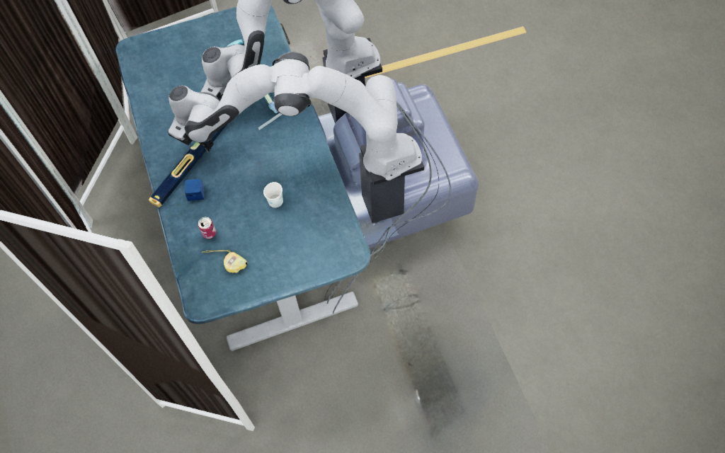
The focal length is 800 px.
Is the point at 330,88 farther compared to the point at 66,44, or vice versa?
the point at 66,44

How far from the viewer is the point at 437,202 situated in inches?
134.51

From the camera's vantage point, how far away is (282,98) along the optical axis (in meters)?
2.571

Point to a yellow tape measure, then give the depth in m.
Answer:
(231, 265), 2.846 m

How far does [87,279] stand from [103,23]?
2.147m

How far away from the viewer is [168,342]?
2.459 m

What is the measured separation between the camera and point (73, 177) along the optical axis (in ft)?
11.761

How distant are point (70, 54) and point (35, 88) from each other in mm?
255

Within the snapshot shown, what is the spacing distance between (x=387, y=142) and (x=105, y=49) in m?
1.672

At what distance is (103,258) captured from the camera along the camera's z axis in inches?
75.71

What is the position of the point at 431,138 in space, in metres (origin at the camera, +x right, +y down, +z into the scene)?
(0.306, -0.391, 3.533)

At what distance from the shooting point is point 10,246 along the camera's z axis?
2.044m

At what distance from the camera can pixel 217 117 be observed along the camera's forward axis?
8.878 ft

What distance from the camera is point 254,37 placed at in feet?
9.070

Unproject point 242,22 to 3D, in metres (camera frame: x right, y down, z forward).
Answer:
(-0.415, -0.706, 2.753)

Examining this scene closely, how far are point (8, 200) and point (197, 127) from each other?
28.26 inches

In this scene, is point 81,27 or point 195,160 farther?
point 81,27

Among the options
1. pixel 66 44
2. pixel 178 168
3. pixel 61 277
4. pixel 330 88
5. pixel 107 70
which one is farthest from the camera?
pixel 107 70
